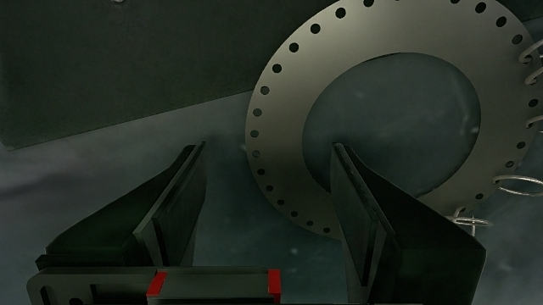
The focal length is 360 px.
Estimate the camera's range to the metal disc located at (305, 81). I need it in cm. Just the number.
15.7
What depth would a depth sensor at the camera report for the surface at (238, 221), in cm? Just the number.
20.5
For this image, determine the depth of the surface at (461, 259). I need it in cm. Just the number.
9.1
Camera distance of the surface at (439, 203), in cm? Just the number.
19.4
